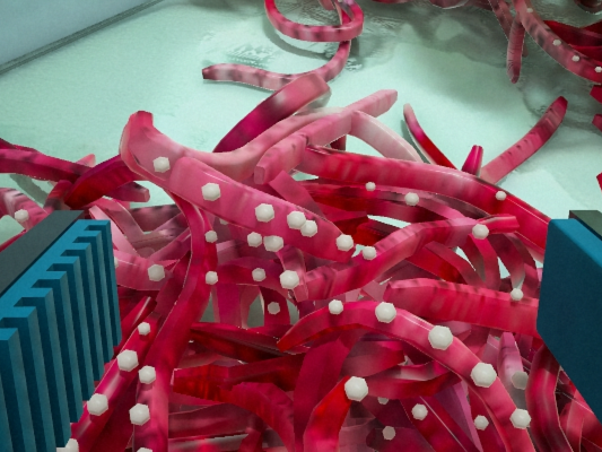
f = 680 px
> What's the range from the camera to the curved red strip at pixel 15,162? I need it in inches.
10.0 inches
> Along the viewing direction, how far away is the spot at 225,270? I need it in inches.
8.4 inches
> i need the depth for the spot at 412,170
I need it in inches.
9.2 inches
